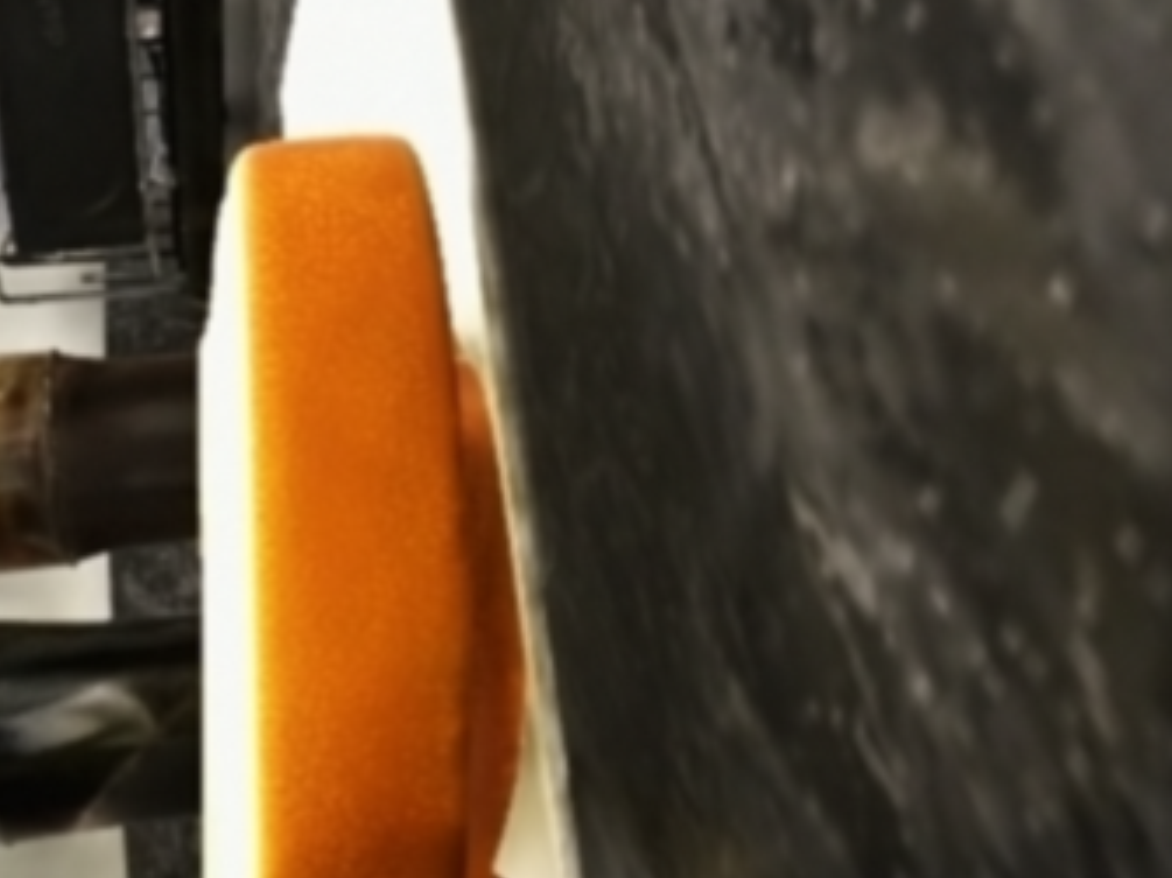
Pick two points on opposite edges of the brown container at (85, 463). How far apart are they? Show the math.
Real span ≈ 8.5 cm
Edge pixels: (12, 353), (24, 573)
Span in pixels = sqrt((24 - 12)^2 + (573 - 353)^2) = 220 px
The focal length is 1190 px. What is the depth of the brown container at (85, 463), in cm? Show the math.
Distance from the camera = focal length * real span / span in pixels = 1190 * 8.5 / 220 = 46.0 cm
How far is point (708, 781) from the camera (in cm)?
12.6
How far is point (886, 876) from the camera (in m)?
0.09
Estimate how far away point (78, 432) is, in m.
0.43
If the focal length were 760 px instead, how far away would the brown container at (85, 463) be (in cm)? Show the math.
Distance from the camera = focal length * real span / span in pixels = 760 * 8.5 / 220 = 29.4 cm
